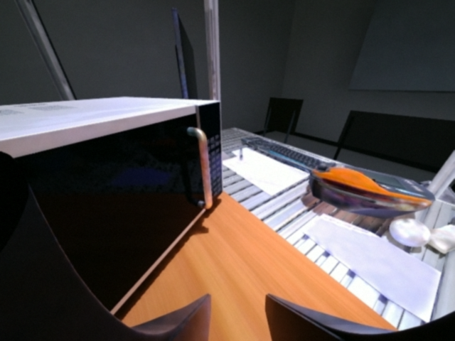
Should the hand be moved left or right to match up with the spot at pixel (435, 317)?
Right

Say the depth of the spot at pixel (60, 216).
Roughly 0.135m

how far sideways is the spot at pixel (48, 111) from the tool tip
Left by 0.248m

which direction should the robot hand go, and how much, to face the spot at pixel (60, 216) straight on
Left by 0.151m / up by 0.031m

